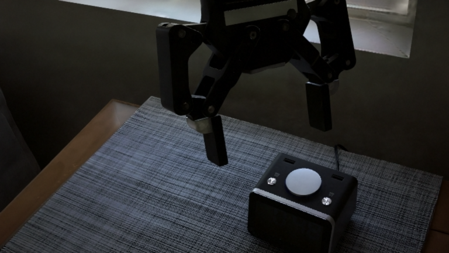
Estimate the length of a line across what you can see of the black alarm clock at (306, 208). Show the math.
Actual size ≈ 11.2 cm
Edges: (251, 190), (348, 222)
Size in the image = √((348 − 251)² + (222 − 190)²) = 102 px
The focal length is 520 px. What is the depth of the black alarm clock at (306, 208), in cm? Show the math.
Depth = focal length × actual size / size in the image = 520 × 11.2 / 102 = 57.1 cm
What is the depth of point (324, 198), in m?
0.545
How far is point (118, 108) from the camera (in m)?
0.814
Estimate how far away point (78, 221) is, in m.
0.648
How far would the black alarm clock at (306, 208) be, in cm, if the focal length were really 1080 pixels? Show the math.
Depth = focal length × actual size / size in the image = 1080 × 11.2 / 102 = 118.6 cm
